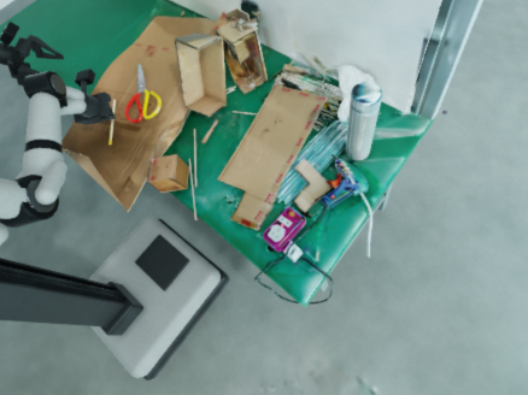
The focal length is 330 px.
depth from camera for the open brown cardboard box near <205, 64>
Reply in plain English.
The camera sees the open brown cardboard box near <205, 64> at a depth of 38.2 in.

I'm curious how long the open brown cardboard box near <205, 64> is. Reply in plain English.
The maximum extent of the open brown cardboard box near <205, 64> is roughly 9.0 in.

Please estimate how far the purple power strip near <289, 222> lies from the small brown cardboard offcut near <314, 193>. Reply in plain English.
The Euclidean distance from the purple power strip near <289, 222> to the small brown cardboard offcut near <314, 193> measures 4.2 in.

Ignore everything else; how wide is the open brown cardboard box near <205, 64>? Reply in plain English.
The estimated width of the open brown cardboard box near <205, 64> is 5.0 in.

